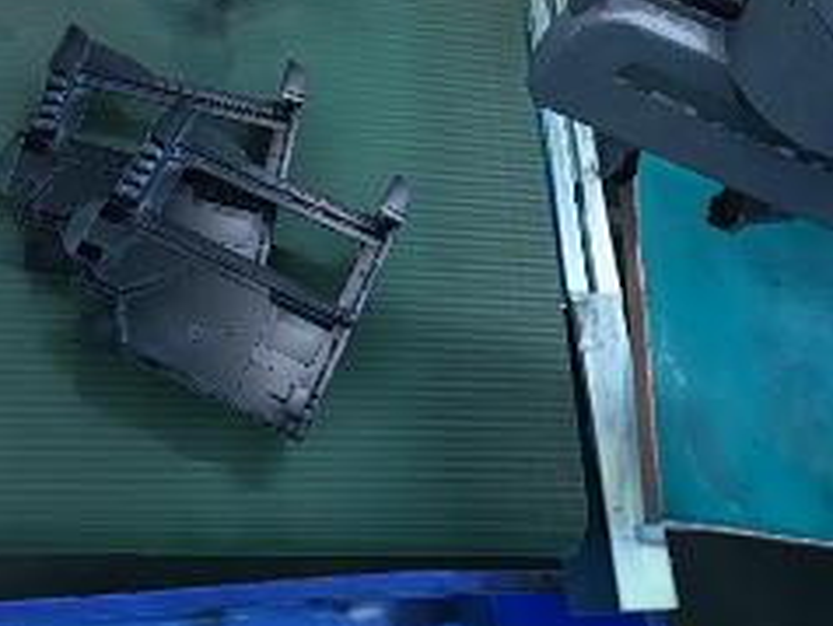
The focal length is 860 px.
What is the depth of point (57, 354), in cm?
55.1
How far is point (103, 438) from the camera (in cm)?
53.5
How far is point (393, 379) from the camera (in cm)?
58.3
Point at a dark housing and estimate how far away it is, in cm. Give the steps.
Position in the image: (281, 365)
Edge pixels: (98, 195), (360, 314)
Size in pixels = √((360 - 98)² + (314 - 195)²) = 288 px
Actual size ≈ 17.6 cm
Depth = focal length × actual size / size in pixels = 860 × 17.6 / 288 = 52.6 cm
